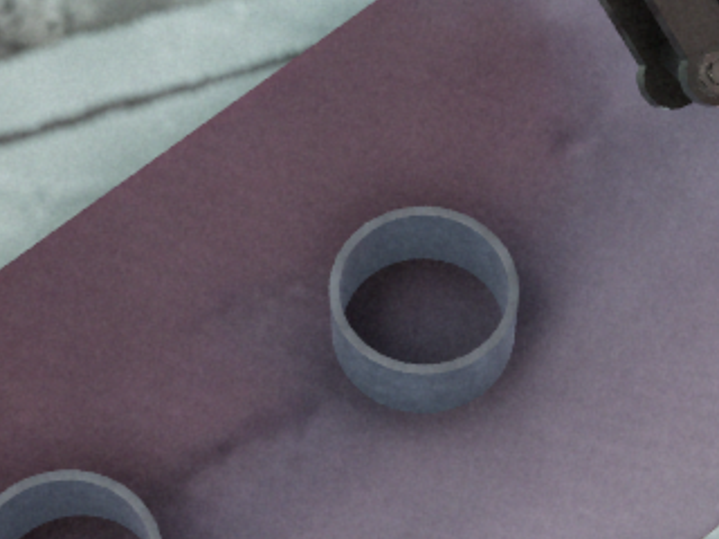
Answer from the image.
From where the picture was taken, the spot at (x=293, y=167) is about 0.34 meters away.
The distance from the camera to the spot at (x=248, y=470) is 0.32 meters.
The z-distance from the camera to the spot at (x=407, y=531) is 0.31 meters.
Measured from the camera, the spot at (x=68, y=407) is 0.32 meters away.
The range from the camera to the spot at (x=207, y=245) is 0.34 meters.
